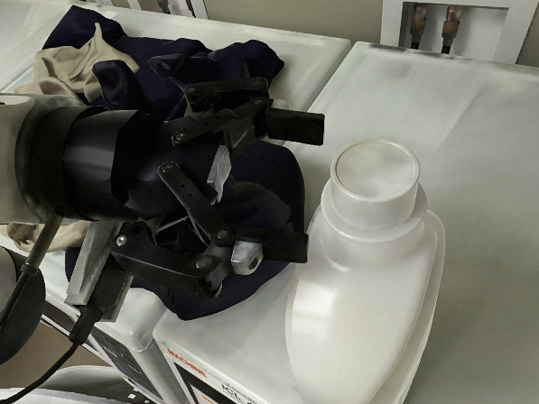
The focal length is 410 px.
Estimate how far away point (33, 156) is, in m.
0.24
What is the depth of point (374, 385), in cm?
23.4
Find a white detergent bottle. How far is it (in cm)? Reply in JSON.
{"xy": [358, 309], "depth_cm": 23.5}
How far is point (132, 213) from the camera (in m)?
0.24
